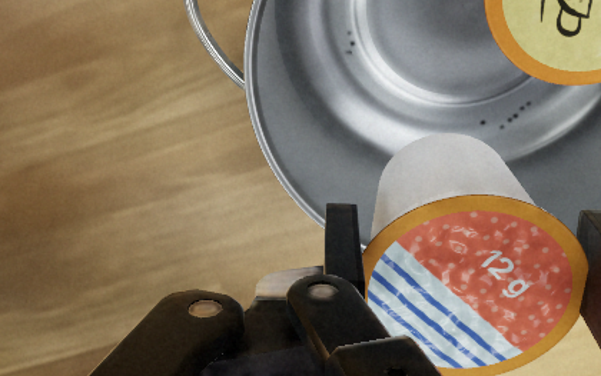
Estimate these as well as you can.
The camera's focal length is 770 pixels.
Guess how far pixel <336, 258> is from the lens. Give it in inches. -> It's roughly 6 inches from the lens.
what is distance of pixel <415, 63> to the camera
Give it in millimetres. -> About 238 millimetres.
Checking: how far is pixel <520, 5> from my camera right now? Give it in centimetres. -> Somewhere near 18 centimetres.
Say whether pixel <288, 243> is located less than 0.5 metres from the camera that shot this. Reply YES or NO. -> YES.
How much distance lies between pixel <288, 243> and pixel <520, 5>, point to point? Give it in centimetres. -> Straight line: 13 centimetres.
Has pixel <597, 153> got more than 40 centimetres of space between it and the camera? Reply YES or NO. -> NO.
